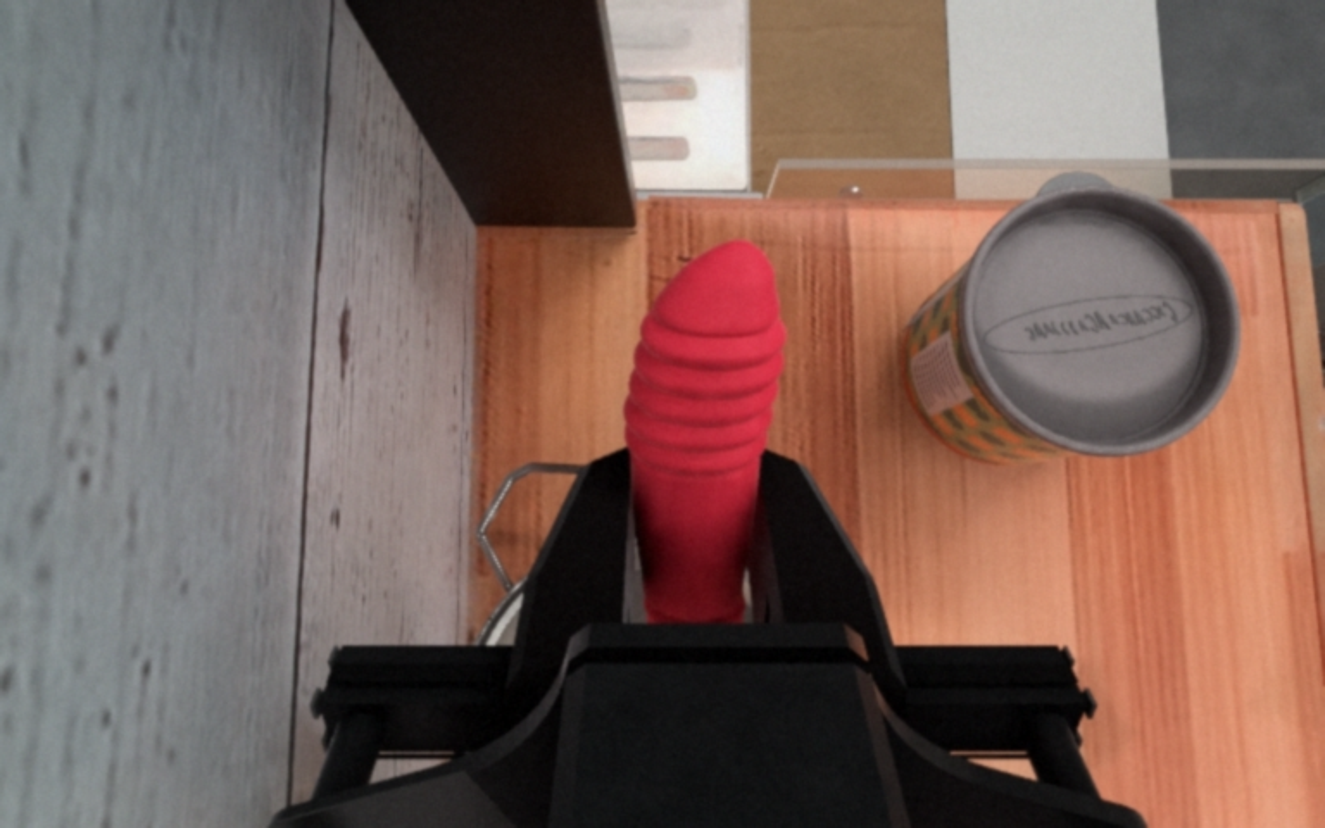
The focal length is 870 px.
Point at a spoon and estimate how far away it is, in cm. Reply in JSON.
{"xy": [715, 337], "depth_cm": 11.8}
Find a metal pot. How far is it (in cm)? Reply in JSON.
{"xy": [496, 632], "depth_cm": 22.1}
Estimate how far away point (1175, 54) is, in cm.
108.7
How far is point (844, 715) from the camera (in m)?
0.075
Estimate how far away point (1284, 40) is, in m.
1.091
